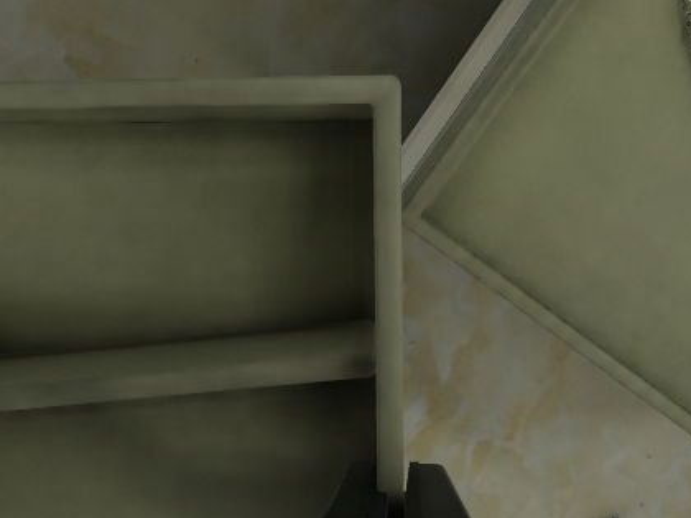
Along the camera's viewing axis, the spot at pixel x=293, y=456 is 152mm out.
Measured from the camera, the spot at pixel x=486, y=464 sits behind the spot at pixel x=204, y=81 by 211mm.
Measured in 3D, the distance from the spot at pixel x=268, y=405 to the spot at pixel x=678, y=485 is 235mm.
The estimated depth of the spot at pixel x=135, y=71 from the camera is 317mm.
